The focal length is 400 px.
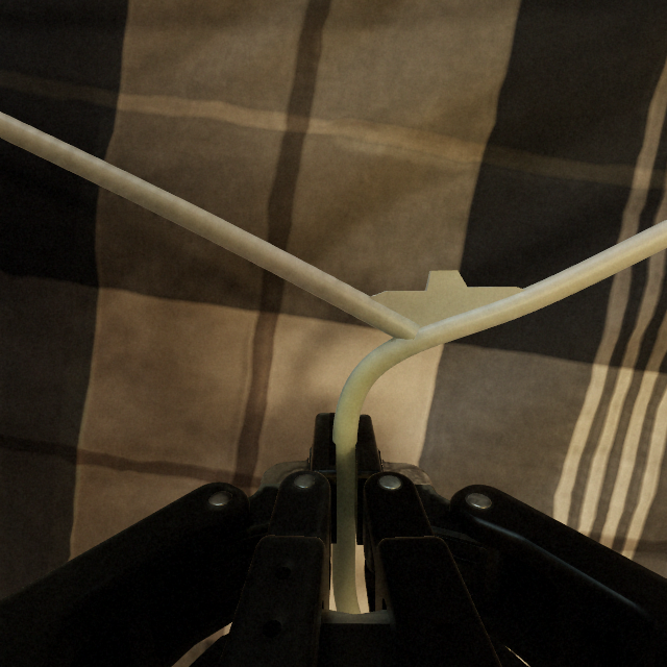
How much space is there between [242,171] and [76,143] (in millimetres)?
69

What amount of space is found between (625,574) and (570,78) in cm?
17.1

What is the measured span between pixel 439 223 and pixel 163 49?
0.132 m

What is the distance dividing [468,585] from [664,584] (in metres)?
0.034

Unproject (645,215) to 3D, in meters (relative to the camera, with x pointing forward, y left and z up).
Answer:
(0.162, -0.126, 0.048)

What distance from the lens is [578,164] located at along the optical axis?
16.5 centimetres

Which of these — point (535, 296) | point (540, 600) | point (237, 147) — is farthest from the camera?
point (237, 147)

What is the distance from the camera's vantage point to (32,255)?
6.58 inches

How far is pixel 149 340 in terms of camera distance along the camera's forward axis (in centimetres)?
17.0

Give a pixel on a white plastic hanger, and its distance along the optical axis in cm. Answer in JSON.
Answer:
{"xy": [425, 329], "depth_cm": 10.8}

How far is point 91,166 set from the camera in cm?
11.0

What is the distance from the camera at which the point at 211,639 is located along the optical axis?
180mm

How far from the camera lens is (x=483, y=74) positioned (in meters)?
0.154

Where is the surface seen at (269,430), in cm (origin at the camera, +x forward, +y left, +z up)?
(17.6, 2.8, -4.3)

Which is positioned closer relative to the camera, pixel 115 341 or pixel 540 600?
pixel 540 600

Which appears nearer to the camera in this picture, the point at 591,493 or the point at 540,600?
the point at 540,600

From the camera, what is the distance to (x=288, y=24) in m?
0.159

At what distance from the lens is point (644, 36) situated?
0.153m
